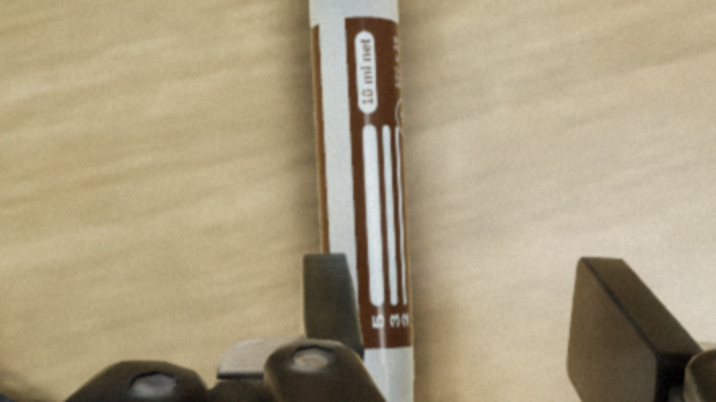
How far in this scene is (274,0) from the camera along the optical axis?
216 mm

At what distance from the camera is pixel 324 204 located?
0.652ft

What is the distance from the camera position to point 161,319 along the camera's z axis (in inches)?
8.14

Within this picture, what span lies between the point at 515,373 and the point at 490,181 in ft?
0.130

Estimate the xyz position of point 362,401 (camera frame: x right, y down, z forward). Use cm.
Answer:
(0.0, 2.2, 11.3)

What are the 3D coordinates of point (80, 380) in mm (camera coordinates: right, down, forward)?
(-57, 36, 204)

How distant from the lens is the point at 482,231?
0.705 feet

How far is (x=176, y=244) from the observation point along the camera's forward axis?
208 mm

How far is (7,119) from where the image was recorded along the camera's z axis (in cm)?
20.8

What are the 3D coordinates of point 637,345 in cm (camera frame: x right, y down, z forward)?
(3.7, 1.9, 14.2)

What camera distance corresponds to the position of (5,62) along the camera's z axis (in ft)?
0.685

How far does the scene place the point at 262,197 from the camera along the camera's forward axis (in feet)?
0.693

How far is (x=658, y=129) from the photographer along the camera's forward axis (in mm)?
221
